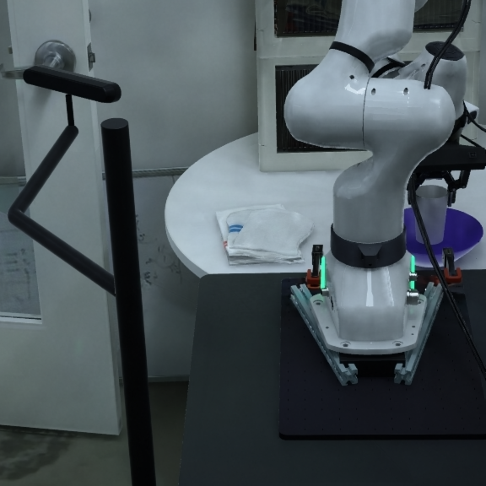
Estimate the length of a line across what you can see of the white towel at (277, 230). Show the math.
Actual size ≈ 16.4 cm
Edges: (227, 224), (308, 235)
Size in the image = √((308 - 227)² + (235 - 224)²) = 82 px
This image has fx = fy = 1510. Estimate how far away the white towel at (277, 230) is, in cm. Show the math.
Depth = focal length · actual size / size in the image = 1510 · 16.4 / 82 = 302.0 cm
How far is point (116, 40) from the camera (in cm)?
353.4
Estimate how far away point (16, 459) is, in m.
3.670
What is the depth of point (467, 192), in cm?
316.4
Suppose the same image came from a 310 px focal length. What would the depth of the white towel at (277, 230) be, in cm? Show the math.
Depth = focal length · actual size / size in the image = 310 · 16.4 / 82 = 62.0 cm
